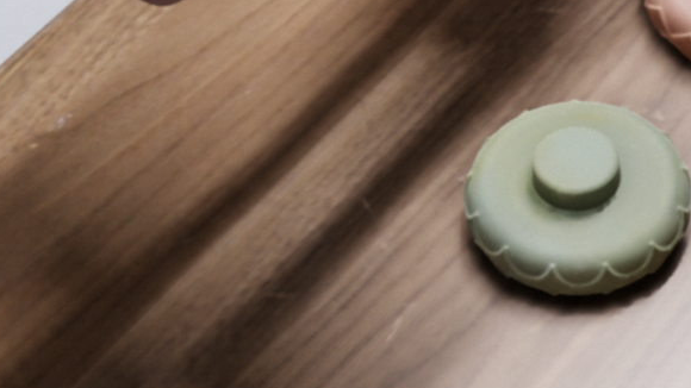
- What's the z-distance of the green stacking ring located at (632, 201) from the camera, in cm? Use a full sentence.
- From the viewpoint of this photo, the green stacking ring located at (632, 201) is 59.7 cm away.
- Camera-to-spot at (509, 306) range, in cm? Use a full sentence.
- The spot at (509, 306) sits 60.1 cm from the camera.
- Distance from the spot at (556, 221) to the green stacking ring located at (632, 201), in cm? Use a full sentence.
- The distance from the green stacking ring located at (632, 201) to the spot at (556, 221) is 2.2 cm.
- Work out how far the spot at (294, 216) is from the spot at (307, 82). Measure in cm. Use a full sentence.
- A string stretched from the spot at (294, 216) to the spot at (307, 82) would measure 5.3 cm.
